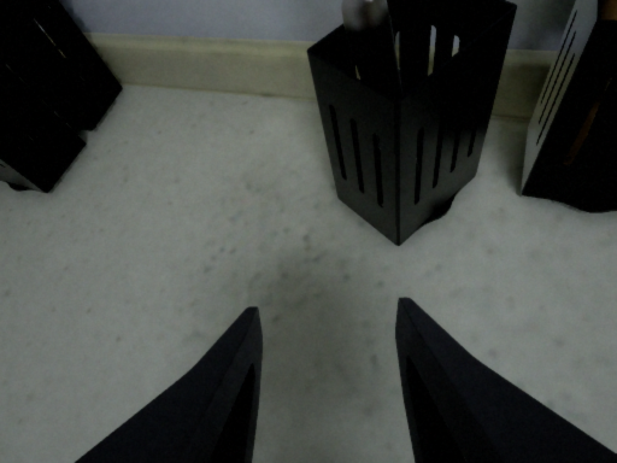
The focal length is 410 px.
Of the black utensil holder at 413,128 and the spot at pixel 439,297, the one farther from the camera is the spot at pixel 439,297.
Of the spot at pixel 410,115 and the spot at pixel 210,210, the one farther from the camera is the spot at pixel 210,210.
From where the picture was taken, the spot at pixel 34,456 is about 10.4 inches away.
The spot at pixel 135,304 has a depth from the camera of 11.9 inches.
